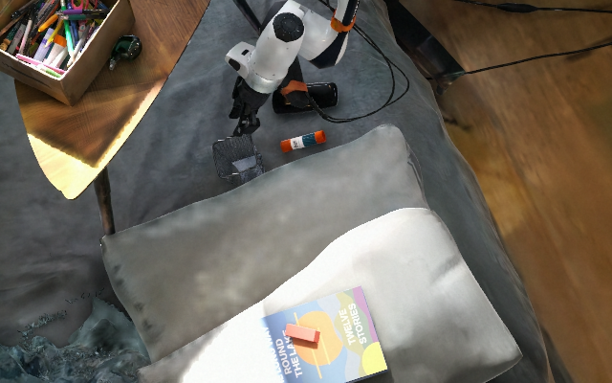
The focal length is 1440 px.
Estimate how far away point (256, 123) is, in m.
3.18
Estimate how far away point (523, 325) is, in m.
3.21
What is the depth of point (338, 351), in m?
2.86
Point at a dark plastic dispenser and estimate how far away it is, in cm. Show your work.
Location: (127, 46)
Edges: (110, 55), (141, 43)
Size in the image = √((141 − 110)² + (55 − 43)²) = 33 px
Physical size ≈ 6.8 cm
Depth = focal length × physical size / size in the image = 1440 × 6.8 / 33 = 296.7 cm
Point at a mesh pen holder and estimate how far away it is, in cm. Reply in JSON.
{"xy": [248, 171], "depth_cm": 337.4}
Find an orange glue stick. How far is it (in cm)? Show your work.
Location: (313, 140)
Edges: (290, 144), (325, 135)
Size in the image = √((325 − 290)² + (144 − 135)²) = 36 px
Physical size ≈ 8.2 cm
Depth = focal length × physical size / size in the image = 1440 × 8.2 / 36 = 328.0 cm
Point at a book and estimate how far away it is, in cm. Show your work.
Location: (306, 361)
Edges: (261, 364), (374, 328)
Size in the image = √((374 − 261)² + (364 − 328)²) = 119 px
Physical size ≈ 23.8 cm
Depth = focal length × physical size / size in the image = 1440 × 23.8 / 119 = 288.0 cm
